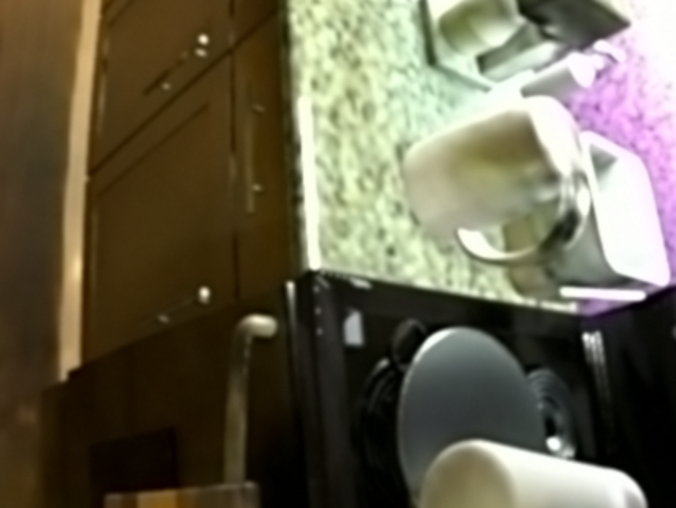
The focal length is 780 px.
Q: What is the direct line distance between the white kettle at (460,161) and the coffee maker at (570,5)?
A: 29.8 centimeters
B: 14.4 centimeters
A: A
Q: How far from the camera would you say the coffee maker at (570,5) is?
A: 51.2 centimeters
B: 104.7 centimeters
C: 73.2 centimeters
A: B
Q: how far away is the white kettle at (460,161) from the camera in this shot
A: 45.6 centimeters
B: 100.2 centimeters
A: B
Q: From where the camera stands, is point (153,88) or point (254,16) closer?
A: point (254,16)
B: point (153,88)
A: A
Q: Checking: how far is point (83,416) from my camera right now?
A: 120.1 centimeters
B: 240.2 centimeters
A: A
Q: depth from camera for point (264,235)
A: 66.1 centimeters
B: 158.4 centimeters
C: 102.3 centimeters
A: C
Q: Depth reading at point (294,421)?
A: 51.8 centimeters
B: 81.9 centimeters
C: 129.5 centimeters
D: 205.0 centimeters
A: B
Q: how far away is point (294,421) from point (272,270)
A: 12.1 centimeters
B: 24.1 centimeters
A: B
